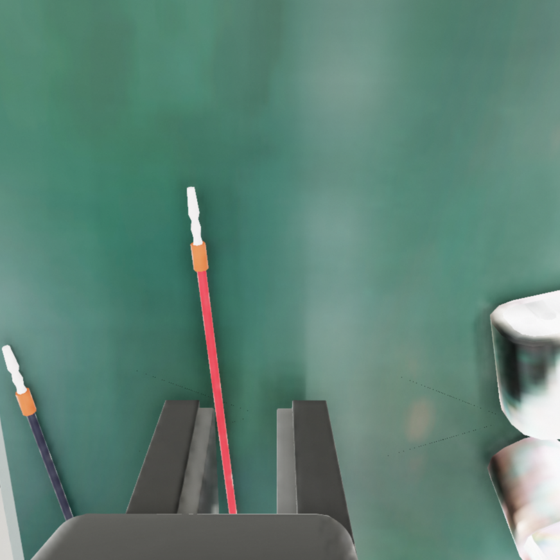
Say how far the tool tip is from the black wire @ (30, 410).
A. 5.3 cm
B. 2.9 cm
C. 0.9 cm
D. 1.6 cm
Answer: A.
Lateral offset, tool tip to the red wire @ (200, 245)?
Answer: 1.0 cm to the left
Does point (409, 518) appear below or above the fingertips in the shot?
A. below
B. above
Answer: A.
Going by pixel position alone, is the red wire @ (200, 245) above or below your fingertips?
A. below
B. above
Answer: B.
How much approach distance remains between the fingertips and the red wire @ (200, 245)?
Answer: 1.7 cm
